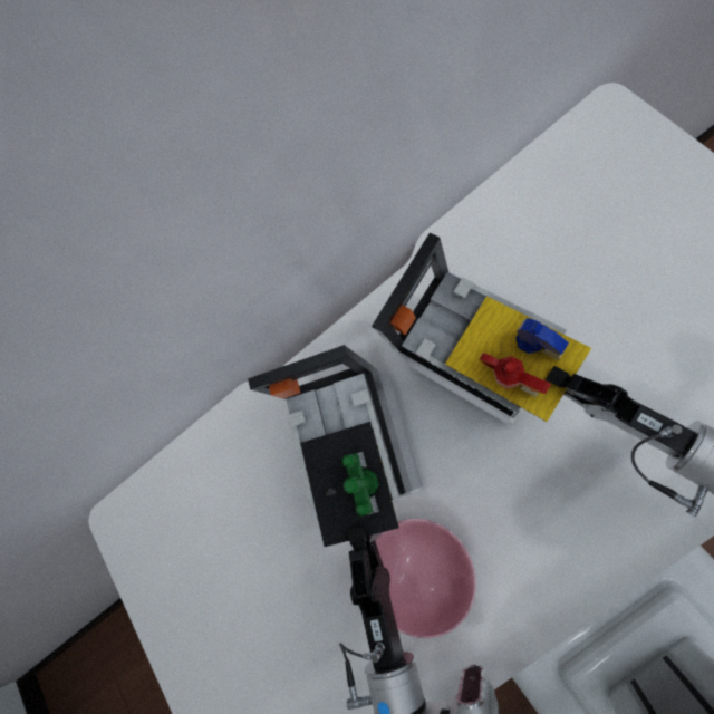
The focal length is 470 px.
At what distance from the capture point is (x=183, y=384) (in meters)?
0.732

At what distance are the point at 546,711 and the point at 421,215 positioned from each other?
3.419 feet

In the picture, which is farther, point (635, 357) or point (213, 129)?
point (635, 357)

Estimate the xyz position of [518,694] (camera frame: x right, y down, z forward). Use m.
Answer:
(0.432, 0.905, 1.265)

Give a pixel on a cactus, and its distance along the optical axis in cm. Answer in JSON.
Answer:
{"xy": [360, 481], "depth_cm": 52.6}

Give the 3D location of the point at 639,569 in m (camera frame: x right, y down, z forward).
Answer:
(0.375, 0.282, 0.626)

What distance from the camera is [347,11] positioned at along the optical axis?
406 mm

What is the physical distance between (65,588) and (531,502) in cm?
114.5

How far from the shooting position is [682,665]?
2.766 ft

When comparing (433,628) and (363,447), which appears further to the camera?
(433,628)

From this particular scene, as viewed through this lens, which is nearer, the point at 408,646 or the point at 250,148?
the point at 250,148

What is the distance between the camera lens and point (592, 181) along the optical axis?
74.4cm

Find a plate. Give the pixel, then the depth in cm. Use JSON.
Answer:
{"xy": [325, 451], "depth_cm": 59.7}

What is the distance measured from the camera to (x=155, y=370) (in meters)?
0.658

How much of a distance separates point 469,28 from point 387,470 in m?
0.500

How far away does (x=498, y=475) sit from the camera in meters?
0.697

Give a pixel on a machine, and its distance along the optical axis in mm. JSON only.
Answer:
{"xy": [372, 398], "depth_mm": 605}

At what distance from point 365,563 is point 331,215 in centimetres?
42.9

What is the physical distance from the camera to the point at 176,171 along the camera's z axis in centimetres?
42.9

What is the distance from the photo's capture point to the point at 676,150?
2.358 ft
